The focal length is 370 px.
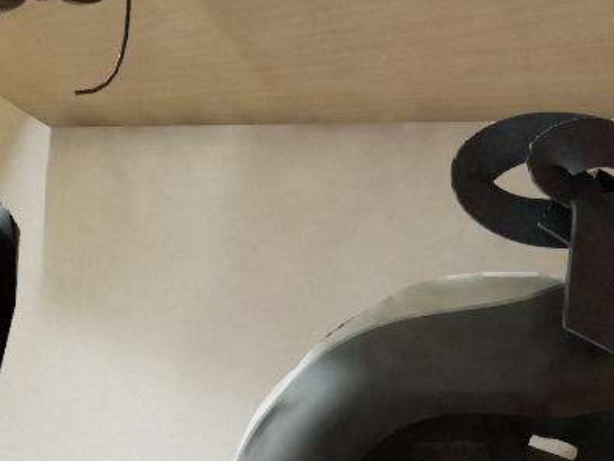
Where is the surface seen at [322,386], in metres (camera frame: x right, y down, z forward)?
(0.003, 0.046, 0.112)

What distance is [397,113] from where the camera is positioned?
27.35 inches

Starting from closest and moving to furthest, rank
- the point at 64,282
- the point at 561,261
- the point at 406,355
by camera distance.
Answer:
1. the point at 406,355
2. the point at 561,261
3. the point at 64,282

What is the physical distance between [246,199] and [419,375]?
27.68 inches

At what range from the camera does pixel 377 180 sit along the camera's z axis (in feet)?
2.283

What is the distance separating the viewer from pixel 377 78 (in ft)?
2.028

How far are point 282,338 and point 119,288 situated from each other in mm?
435

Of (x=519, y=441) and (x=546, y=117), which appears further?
(x=519, y=441)

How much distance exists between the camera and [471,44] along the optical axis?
519 millimetres

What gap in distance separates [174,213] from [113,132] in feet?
1.395

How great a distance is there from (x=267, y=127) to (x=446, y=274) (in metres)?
0.488

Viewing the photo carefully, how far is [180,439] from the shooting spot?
650 mm

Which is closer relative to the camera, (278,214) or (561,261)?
(561,261)

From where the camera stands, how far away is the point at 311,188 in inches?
29.01

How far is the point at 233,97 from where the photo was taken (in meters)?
0.758

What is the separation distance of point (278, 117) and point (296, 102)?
0.080 m

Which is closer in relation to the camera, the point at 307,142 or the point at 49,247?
the point at 307,142

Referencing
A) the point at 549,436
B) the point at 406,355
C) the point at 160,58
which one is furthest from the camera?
the point at 160,58

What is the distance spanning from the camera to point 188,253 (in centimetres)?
78.5

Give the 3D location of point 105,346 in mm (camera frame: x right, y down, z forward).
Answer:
(-457, 258, 776)

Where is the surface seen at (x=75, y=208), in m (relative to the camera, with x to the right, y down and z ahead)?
(-0.675, -0.066, 0.976)

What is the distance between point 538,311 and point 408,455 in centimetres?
11.1

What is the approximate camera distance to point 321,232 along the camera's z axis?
698 millimetres
